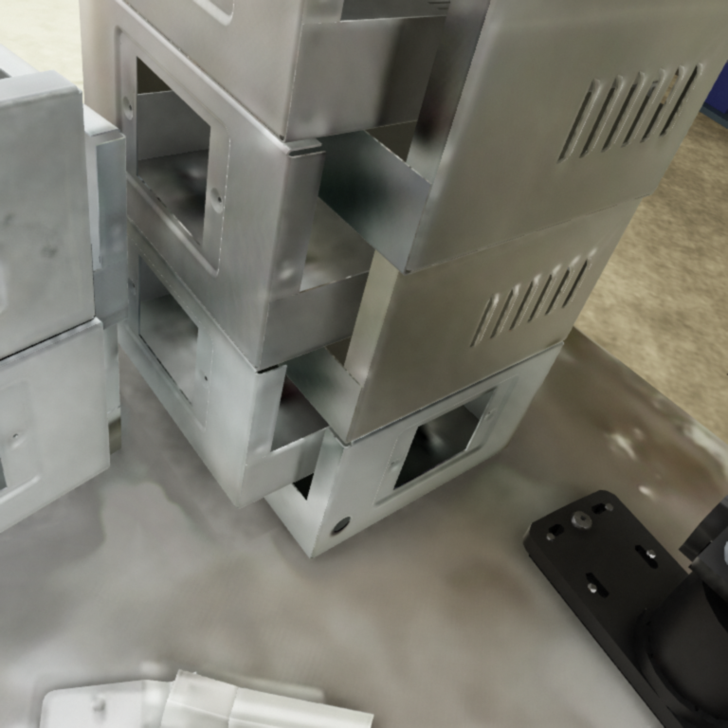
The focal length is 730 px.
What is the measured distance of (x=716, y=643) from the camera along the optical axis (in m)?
0.309

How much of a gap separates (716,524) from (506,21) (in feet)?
0.670

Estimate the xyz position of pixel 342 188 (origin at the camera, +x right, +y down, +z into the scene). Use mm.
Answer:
(-7, -61, 251)

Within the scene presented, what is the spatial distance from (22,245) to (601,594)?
0.317 m

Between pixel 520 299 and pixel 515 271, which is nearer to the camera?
pixel 515 271

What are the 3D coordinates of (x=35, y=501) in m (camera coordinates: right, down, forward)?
(-0.142, 0.059, 0.313)

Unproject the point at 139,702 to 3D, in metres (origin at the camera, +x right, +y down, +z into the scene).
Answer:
(-0.093, 0.140, 0.299)

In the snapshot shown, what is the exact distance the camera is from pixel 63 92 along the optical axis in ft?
0.696

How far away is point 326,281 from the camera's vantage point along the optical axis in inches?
12.81

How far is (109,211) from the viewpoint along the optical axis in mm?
286

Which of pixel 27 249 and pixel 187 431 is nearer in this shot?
pixel 27 249

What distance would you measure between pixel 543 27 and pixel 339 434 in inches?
6.82

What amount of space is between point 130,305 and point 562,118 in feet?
0.761

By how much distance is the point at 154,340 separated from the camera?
0.407 meters

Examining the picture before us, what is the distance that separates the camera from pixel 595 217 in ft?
1.024

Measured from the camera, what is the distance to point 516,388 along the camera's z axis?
0.391 m

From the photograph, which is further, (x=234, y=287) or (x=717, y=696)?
(x=717, y=696)

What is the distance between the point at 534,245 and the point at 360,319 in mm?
80

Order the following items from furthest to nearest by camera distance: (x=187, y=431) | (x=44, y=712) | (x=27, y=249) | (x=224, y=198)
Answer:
(x=187, y=431) → (x=44, y=712) → (x=224, y=198) → (x=27, y=249)

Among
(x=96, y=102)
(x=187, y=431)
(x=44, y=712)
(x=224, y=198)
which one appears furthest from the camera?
(x=187, y=431)

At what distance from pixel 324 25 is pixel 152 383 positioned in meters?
0.229

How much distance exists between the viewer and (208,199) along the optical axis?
10.47 inches

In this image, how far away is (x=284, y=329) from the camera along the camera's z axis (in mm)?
269
